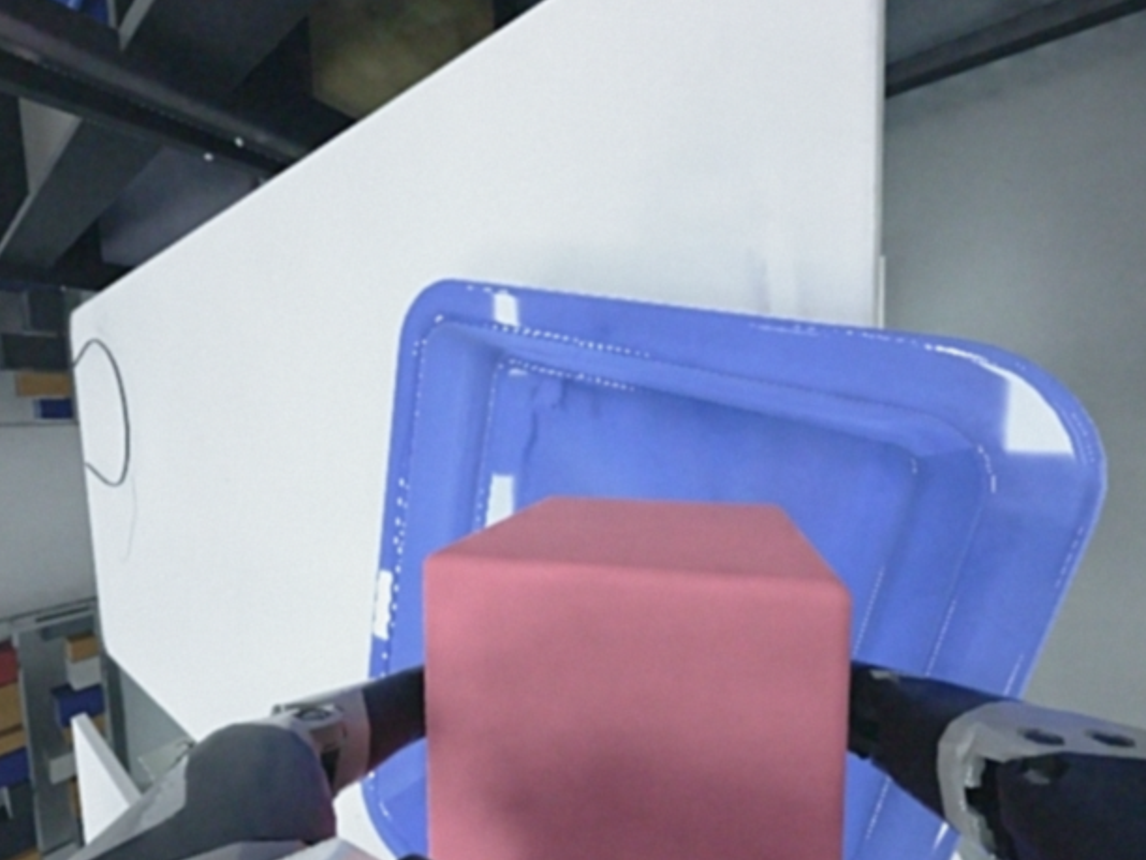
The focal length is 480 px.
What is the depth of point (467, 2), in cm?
95.4
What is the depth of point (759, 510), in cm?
10.6
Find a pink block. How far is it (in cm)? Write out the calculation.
Pixel: (605, 776)
Edge pixels: (427, 753), (846, 768)
Span in pixels = √((846 − 427)² + (768 − 753)²) = 419 px
Physical span ≈ 5.8 cm
Depth = focal length × physical span / span in pixels = 480 × 5.8 / 419 = 6.6 cm
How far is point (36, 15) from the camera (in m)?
0.500
